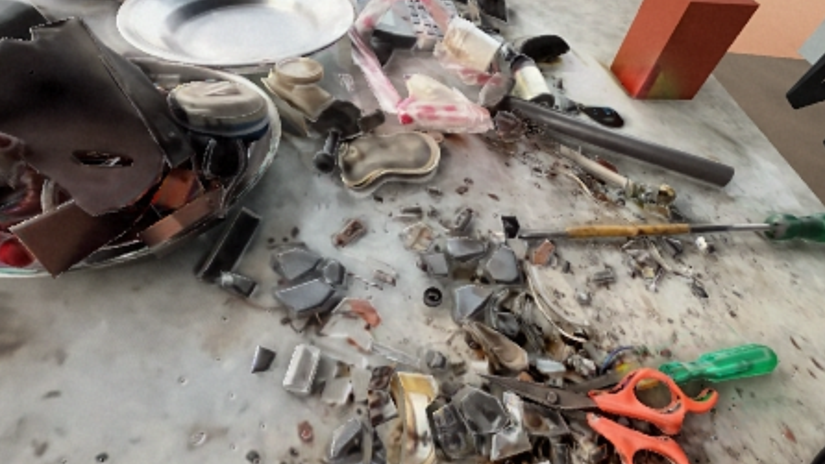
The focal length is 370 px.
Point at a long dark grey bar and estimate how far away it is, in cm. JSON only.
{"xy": [498, 91], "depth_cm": 37.9}
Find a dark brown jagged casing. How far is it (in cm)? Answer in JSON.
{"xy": [71, 69], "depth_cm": 23.2}
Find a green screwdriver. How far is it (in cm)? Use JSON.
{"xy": [766, 363], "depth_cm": 23.5}
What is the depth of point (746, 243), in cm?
32.1
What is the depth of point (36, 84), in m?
0.24
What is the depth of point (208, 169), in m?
0.25
